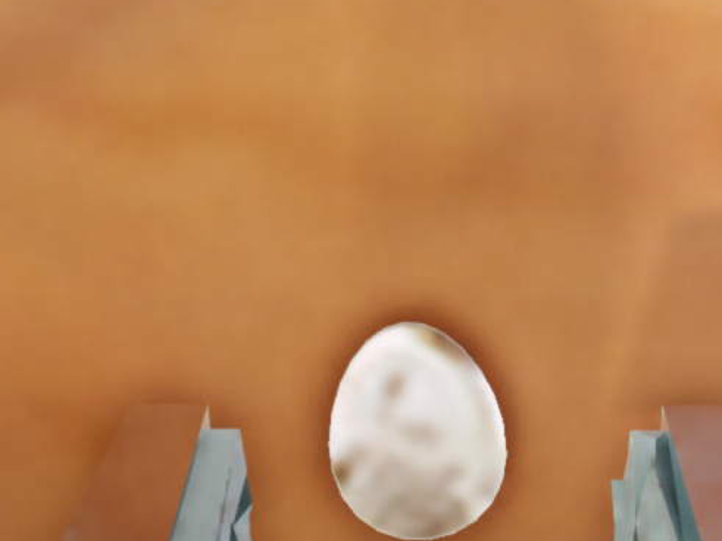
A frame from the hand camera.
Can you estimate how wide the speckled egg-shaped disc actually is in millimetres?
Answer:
13 millimeters
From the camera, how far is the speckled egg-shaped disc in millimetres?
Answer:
99 millimeters
